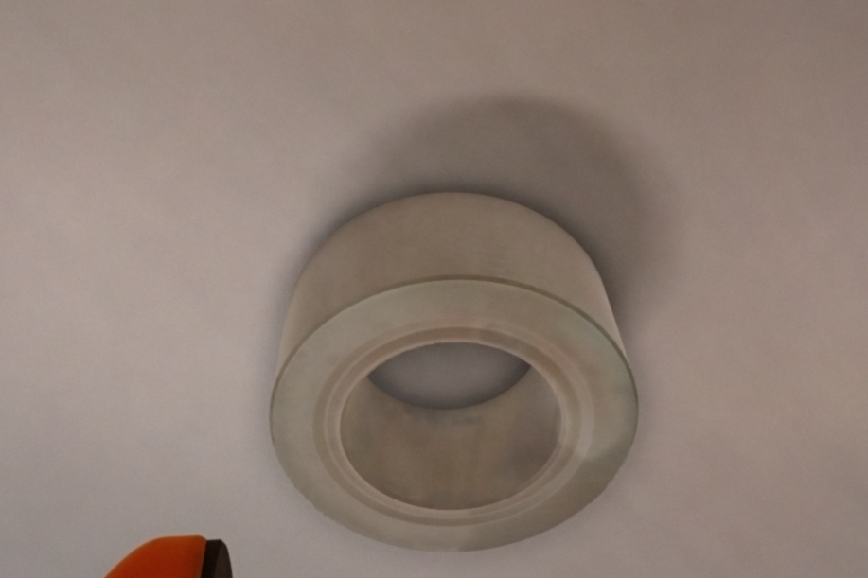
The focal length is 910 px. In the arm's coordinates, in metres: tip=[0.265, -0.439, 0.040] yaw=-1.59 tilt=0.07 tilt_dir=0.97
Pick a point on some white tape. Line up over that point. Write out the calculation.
White tape: pixel (360, 286)
Going straight down, the gripper lands at: (398, 289)
Error right in the picture ≈ -0.004 m
Error up in the picture ≈ -0.001 m
Picture right, in the arm's axes = (cos(yaw), sin(yaw)) = (cos(-1.59), sin(-1.59)) = (-0.019, -1.000)
Picture up, in the arm's axes = (-sin(yaw), cos(yaw)) = (1.000, -0.019)
Move = error right * picture right + error up * picture up = -0.004 * (-0.019, -1.000) + (-0.001) * (1.000, -0.019) = (-0.001, 0.004) m
Goal = tip + move = (0.265, -0.439) + (-0.001, 0.004) = (0.264, -0.435) m
Distance to move = sqrt((-0.001)^2 + 0.004^2) = 0.004 m
Lined up already (within 0.02 m)? 0.004 < 0.02, so yes
